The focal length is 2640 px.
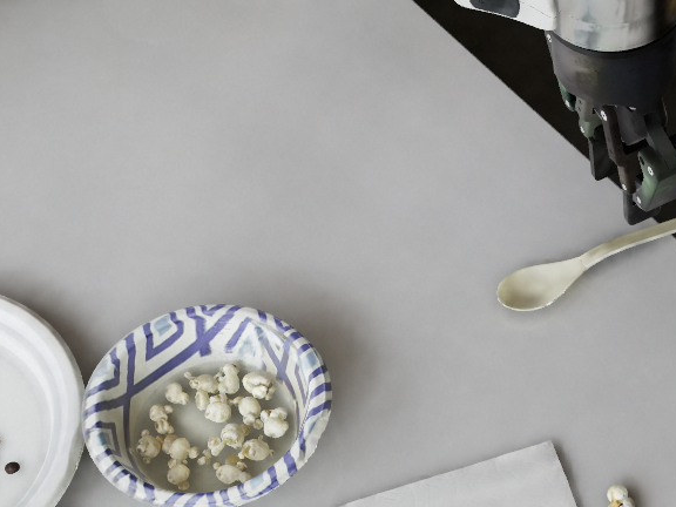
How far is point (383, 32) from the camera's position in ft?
5.96

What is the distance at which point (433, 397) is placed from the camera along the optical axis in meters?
1.63

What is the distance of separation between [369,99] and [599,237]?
0.646 ft

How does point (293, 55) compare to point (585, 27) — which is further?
point (293, 55)

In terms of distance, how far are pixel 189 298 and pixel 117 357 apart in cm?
8.6

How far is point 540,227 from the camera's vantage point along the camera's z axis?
5.574 ft

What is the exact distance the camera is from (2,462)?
1.64 meters

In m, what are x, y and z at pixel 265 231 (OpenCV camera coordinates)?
(-0.047, -0.014, 1.724)

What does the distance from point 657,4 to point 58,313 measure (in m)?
0.48

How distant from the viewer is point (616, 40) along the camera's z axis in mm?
1453

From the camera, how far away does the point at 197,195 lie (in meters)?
1.75

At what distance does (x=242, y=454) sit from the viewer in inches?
63.32

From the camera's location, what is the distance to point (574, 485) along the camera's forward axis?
1.58 m

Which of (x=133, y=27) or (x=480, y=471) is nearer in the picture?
(x=480, y=471)

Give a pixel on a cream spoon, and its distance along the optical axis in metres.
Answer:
[516, 290], 1.666 metres

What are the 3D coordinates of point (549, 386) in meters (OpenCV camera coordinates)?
(0.130, 0.082, 1.625)

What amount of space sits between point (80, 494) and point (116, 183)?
24.2 centimetres

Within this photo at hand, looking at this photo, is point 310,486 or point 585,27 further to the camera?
point 310,486
